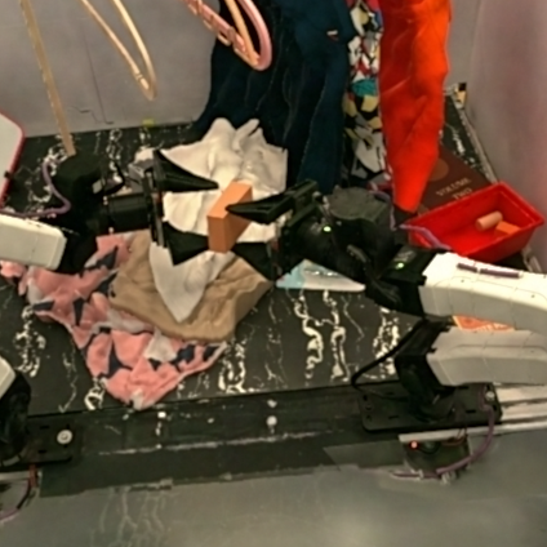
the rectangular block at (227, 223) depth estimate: 99.8cm.
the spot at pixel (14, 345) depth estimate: 118.8cm.
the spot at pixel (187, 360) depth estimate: 113.8cm.
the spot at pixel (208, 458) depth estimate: 104.1cm.
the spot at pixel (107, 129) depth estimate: 156.9cm.
